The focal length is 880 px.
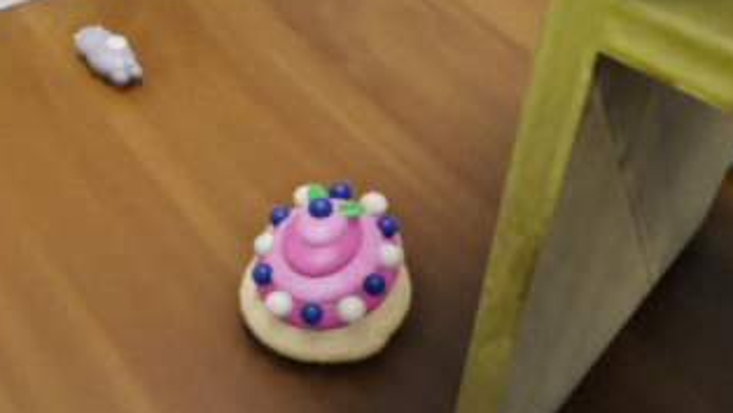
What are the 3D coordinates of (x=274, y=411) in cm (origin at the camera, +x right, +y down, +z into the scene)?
(-2.6, 5.9, 25.4)

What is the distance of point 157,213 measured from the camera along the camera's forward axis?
0.303 m

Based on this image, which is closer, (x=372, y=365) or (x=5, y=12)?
(x=372, y=365)

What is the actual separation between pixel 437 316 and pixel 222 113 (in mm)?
120

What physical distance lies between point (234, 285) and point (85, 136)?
9.0cm

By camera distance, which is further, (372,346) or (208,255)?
(208,255)

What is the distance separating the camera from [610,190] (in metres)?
0.164

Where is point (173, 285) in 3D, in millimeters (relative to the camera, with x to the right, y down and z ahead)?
(-61, 25, 283)

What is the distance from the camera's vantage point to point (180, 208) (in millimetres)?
304

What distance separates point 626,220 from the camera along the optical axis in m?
0.192

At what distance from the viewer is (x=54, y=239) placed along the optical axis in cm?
29.4

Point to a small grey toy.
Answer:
[96, 50]

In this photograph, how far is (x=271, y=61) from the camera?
0.359 metres

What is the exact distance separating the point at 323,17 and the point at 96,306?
0.167 m

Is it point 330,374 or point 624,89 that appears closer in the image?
point 624,89

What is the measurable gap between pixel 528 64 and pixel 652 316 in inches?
5.04

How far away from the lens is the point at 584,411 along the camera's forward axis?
257mm

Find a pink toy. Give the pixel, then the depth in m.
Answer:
(348,253), 0.253 m

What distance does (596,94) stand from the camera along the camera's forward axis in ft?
0.407
